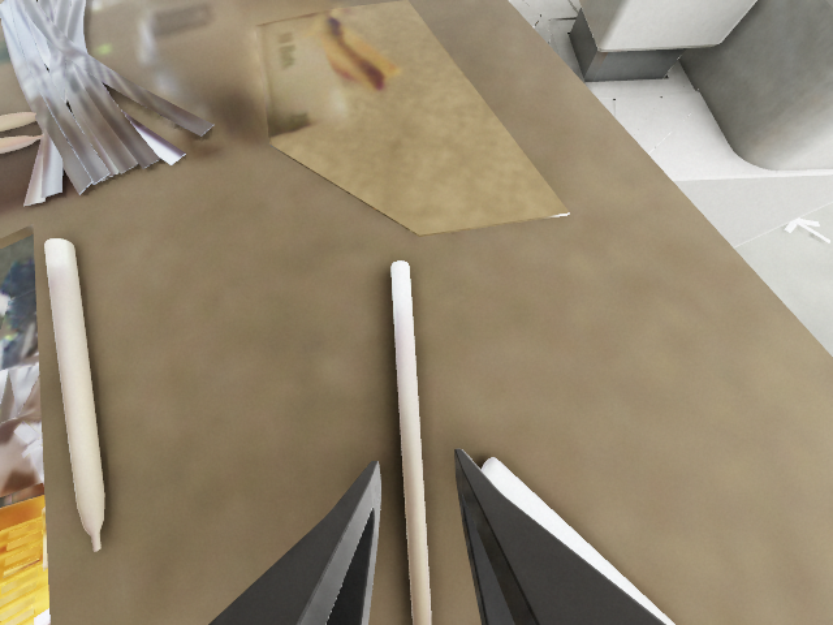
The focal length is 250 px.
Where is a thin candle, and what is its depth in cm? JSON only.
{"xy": [78, 397], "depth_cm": 13.7}
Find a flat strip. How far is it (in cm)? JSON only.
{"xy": [78, 172], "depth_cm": 19.4}
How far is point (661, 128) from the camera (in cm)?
32.7
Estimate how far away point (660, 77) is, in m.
0.36
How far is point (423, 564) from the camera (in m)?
0.11
